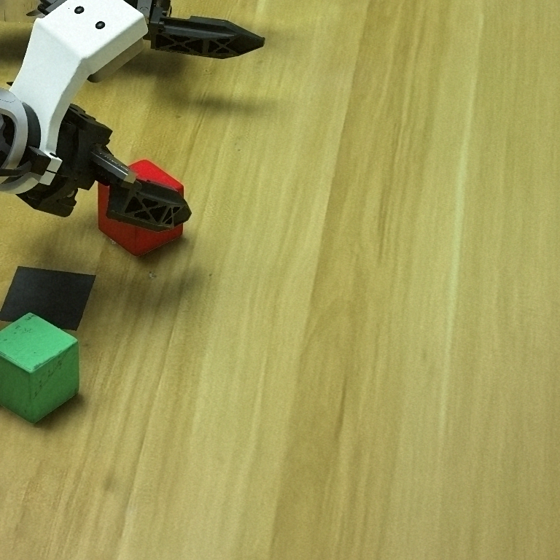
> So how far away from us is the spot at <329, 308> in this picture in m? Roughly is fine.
1.3
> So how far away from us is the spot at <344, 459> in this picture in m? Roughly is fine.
1.2
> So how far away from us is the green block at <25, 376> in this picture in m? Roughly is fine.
1.2
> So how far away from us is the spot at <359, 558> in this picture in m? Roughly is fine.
1.1
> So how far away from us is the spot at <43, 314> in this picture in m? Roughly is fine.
1.3
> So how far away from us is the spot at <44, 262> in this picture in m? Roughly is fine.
1.3
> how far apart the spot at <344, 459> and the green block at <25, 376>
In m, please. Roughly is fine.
0.2
